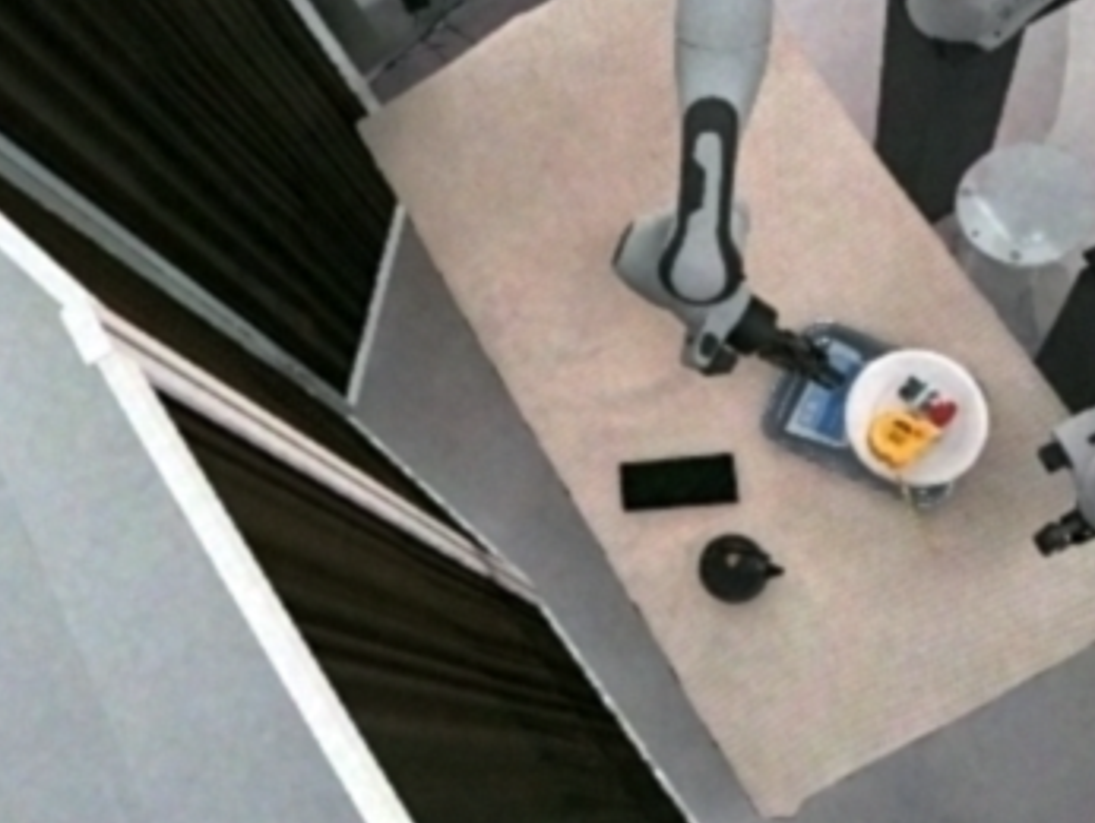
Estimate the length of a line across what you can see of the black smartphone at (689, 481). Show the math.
Actual size: about 16.0 cm
Edges: (620, 487), (737, 478)
Apparent size = sqrt((737 - 620)^2 + (487 - 478)^2) = 117 px
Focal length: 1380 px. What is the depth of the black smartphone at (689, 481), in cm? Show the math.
Distance = focal length * actual size / apparent size = 1380 * 16.0 / 117 = 188.7 cm
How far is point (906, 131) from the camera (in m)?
2.28
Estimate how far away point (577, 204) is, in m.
2.05
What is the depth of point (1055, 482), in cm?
178.5
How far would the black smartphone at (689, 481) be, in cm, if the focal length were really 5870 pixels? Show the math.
Distance = focal length * actual size / apparent size = 5870 * 16.0 / 117 = 802.7 cm
